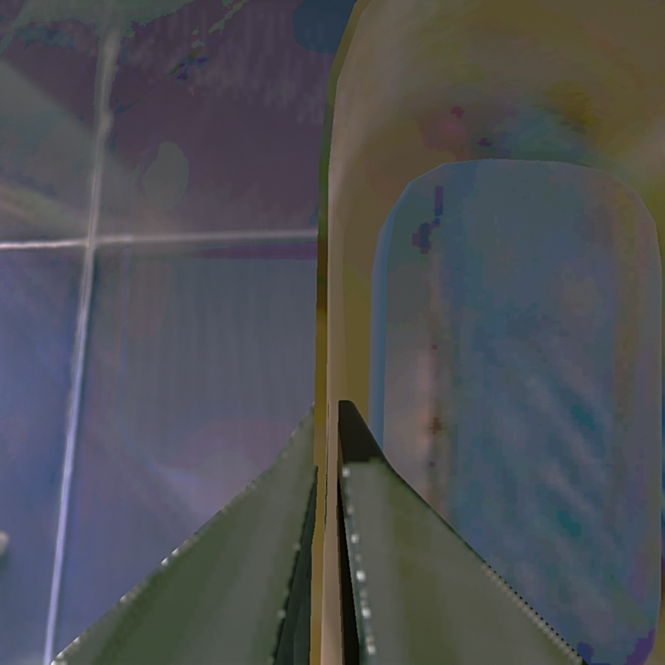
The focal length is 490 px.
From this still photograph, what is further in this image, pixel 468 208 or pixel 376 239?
pixel 376 239

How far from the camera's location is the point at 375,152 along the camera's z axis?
154mm

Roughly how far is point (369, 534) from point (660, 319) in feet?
0.38

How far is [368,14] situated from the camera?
8.5 cm

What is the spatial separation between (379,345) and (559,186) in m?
0.06

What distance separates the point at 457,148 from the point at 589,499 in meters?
0.11

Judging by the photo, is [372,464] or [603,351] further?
[603,351]

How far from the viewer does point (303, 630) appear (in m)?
0.09

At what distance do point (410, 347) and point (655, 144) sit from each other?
0.10 m

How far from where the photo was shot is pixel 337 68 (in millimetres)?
81

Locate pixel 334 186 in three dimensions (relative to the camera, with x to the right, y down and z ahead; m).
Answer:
(0.001, -0.039, 0.132)

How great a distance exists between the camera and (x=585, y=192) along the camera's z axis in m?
0.13

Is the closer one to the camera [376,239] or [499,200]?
[499,200]

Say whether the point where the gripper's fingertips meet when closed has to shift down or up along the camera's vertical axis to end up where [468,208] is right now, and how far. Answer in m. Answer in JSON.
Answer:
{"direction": "up", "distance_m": 0.054}

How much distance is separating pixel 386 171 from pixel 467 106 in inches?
1.19

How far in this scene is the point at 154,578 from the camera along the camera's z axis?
52 mm

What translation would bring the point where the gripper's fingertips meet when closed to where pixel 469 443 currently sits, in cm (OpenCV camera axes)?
(3.6, 0.9, 1.3)

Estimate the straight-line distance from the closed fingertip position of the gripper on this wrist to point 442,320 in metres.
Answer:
0.04

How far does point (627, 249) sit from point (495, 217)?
0.120ft

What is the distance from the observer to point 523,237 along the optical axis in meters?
0.13

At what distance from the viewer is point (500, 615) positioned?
48 millimetres

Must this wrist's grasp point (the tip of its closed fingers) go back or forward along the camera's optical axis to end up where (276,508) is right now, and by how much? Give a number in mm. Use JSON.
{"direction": "back", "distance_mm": 50}

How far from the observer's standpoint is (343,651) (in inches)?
3.51

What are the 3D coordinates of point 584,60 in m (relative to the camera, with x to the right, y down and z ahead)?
(0.064, -0.069, 0.125)

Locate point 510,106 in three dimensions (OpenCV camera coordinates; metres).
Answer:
(0.053, -0.067, 0.147)
